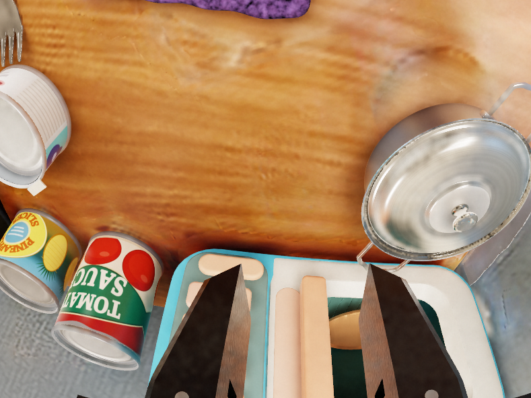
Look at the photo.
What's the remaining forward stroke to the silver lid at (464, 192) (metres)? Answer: 0.069 metres.
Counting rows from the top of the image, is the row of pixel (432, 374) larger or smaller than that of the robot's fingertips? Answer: The row number is larger for pixel (432, 374).
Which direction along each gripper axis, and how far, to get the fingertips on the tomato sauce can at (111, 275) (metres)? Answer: Measured from the fingertips in the gripper's own frame, the tomato sauce can at (111, 275) lies 0.129 metres left, 0.086 metres down and 0.078 metres forward.
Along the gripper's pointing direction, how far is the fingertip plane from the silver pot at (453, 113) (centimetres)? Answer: 8.8 centimetres more.
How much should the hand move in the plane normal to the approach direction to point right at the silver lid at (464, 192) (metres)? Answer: You'd move 0.078 metres right and 0.013 metres down.
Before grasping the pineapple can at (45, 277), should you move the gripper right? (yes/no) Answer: no
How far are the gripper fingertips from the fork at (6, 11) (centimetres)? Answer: It measures 20.0 centimetres.
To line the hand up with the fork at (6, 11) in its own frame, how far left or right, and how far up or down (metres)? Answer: Move the gripper 0.158 metres left and 0.088 metres up.
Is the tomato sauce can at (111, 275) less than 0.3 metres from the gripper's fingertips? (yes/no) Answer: yes
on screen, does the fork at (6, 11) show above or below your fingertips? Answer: In the photo, the fork at (6, 11) is above the fingertips.
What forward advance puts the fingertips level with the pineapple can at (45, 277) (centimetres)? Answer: 6.7 centimetres along the approach axis.
